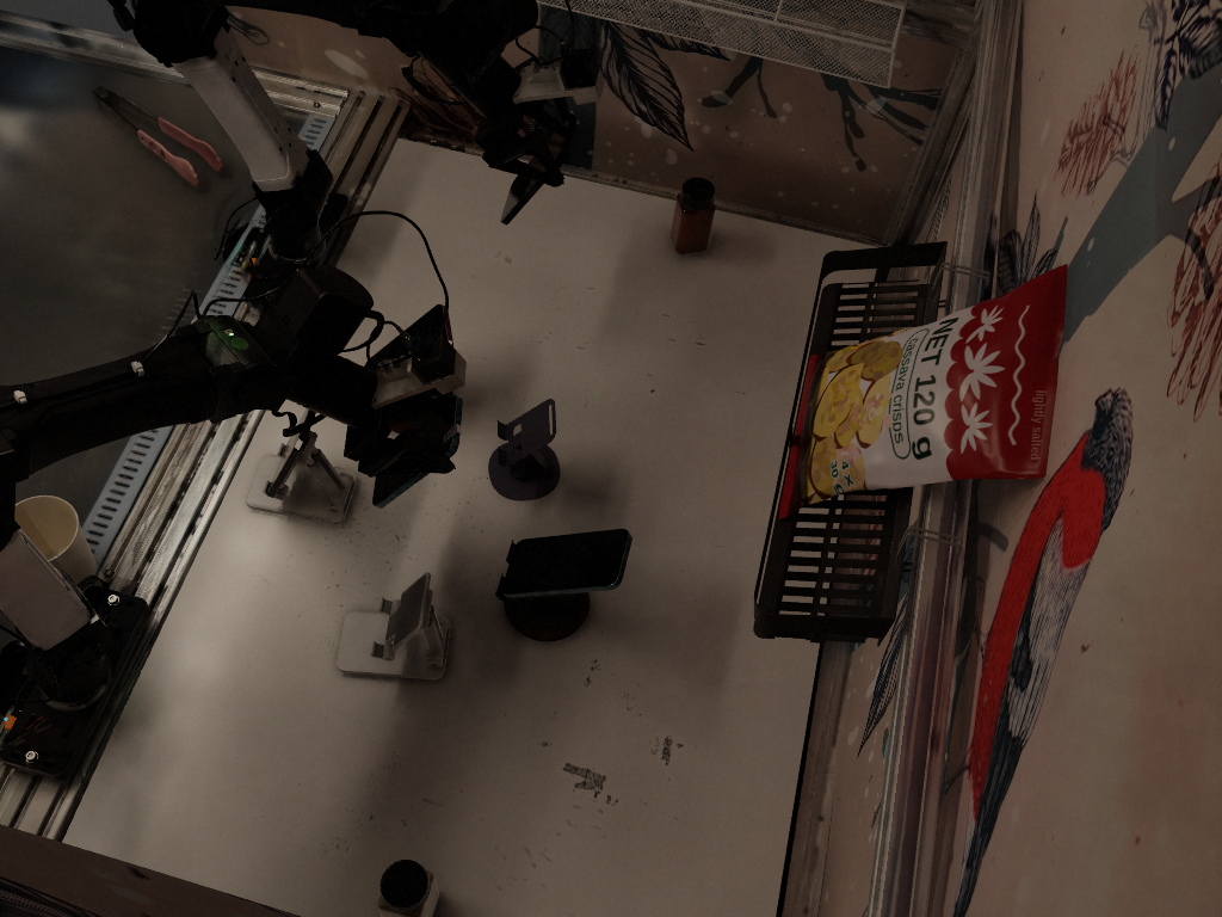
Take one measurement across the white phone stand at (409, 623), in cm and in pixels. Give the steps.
Physical size ~ 11.5 cm
Endpoints: (345, 619), (450, 627)
Size in the image = sqrt((450 - 345)**2 + (627 - 619)**2) = 105 px
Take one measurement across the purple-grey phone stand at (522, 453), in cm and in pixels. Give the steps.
Physical size ~ 10.2 cm
Endpoints: (520, 415), (526, 500)
Size in the image = sqrt((526 - 520)**2 + (500 - 415)**2) = 85 px
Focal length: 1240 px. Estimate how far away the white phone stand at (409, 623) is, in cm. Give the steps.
Depth = focal length * physical size / size in the image = 1240 * 11.5 / 105 = 135.8 cm
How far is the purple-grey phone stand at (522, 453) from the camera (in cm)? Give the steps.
Depth = focal length * physical size / size in the image = 1240 * 10.2 / 85 = 148.8 cm
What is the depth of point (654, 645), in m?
1.37
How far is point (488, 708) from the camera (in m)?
1.32
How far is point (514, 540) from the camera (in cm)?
142.4
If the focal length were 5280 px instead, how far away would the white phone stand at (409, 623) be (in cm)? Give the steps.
Depth = focal length * physical size / size in the image = 5280 * 11.5 / 105 = 578.3 cm
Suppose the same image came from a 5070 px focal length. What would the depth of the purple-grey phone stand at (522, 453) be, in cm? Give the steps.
Depth = focal length * physical size / size in the image = 5070 * 10.2 / 85 = 608.4 cm
